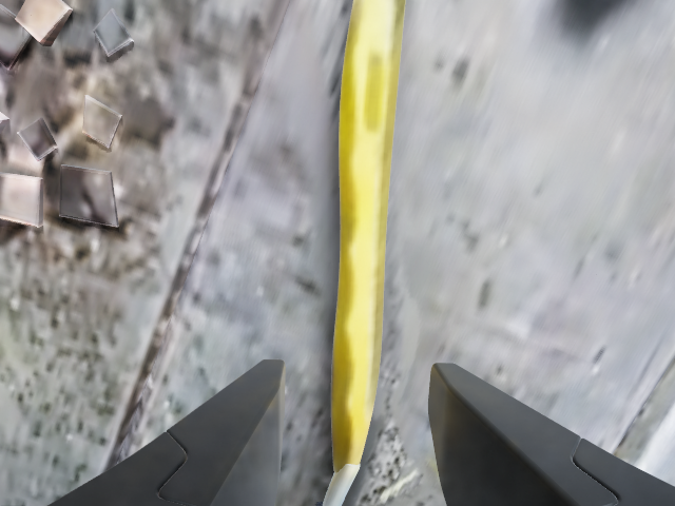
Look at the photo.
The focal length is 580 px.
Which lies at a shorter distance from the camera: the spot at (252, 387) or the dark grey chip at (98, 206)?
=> The spot at (252, 387)
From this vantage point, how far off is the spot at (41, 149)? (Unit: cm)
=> 13.7 cm
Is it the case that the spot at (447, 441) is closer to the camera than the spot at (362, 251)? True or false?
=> True
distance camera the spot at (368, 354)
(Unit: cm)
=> 14.3 cm
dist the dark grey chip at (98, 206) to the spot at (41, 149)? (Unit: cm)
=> 1.8 cm
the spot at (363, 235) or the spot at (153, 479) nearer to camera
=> The spot at (153, 479)
